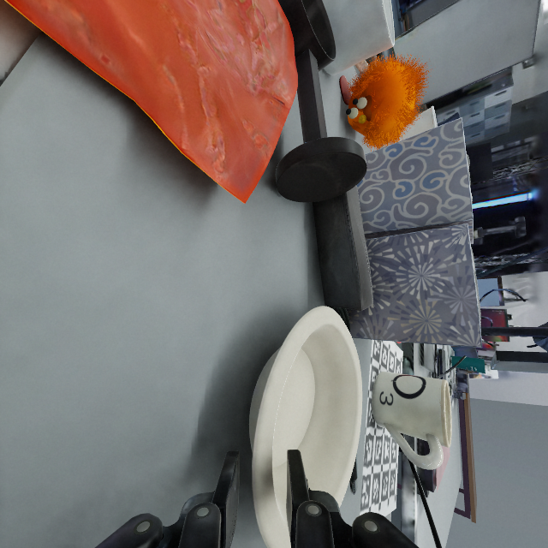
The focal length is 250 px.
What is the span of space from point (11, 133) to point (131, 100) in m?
0.06

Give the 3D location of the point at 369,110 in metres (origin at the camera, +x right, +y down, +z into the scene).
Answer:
(0.126, -0.216, 0.329)

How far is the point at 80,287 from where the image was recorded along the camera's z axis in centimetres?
10.3

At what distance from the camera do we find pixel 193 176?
0.490 ft

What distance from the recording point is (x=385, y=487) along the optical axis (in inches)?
15.88

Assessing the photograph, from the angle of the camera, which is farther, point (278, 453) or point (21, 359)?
point (278, 453)

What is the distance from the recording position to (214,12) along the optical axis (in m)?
0.14

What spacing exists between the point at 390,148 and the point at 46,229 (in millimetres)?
334

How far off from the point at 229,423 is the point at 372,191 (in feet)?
0.94

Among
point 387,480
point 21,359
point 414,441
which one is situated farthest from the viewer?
point 414,441

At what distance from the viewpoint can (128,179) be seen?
0.12m

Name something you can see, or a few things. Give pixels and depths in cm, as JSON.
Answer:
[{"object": "orange fluffy toy", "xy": [378, 116], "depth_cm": 31.6}, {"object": "beige mug", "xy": [408, 413], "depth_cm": 34.4}]

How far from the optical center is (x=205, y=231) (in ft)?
0.51

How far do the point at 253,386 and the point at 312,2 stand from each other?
0.34m

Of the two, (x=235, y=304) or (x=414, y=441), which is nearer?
(x=235, y=304)

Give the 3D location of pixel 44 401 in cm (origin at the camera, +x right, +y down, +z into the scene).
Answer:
(-8.5, 4.7, 9.2)

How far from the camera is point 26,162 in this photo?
0.09 metres

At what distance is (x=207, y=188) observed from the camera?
157 millimetres
